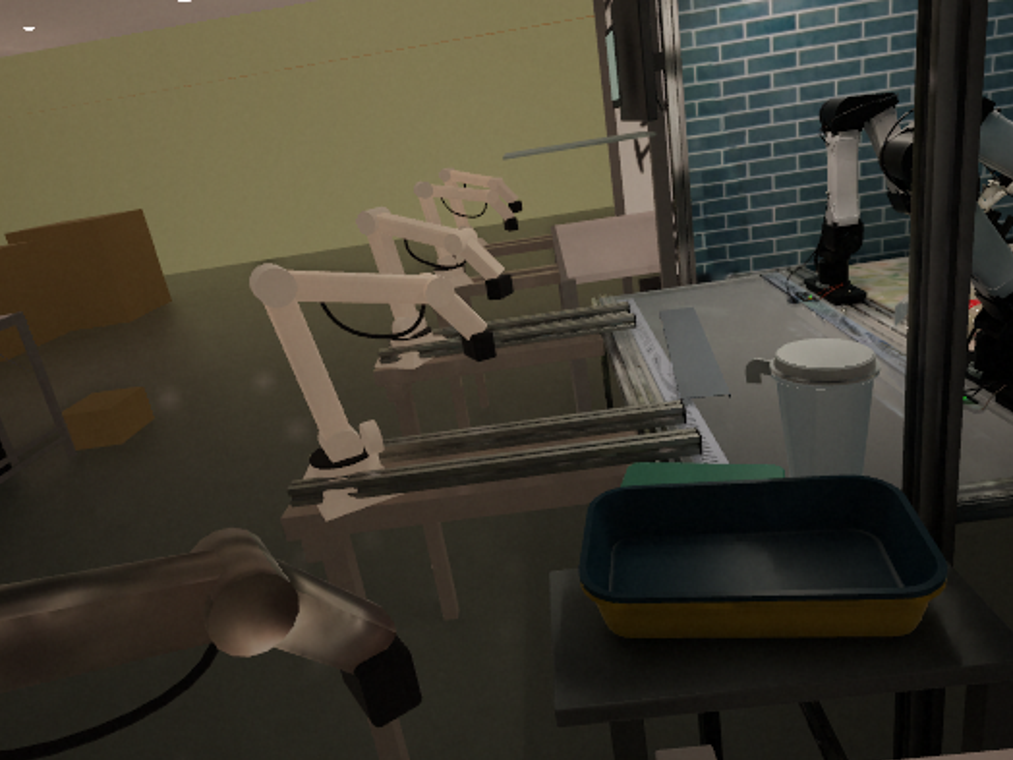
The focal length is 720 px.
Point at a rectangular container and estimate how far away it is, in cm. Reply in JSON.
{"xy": [853, 513], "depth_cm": 76.9}
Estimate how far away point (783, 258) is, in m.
1.924
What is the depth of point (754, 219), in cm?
189.0
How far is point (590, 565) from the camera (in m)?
0.708
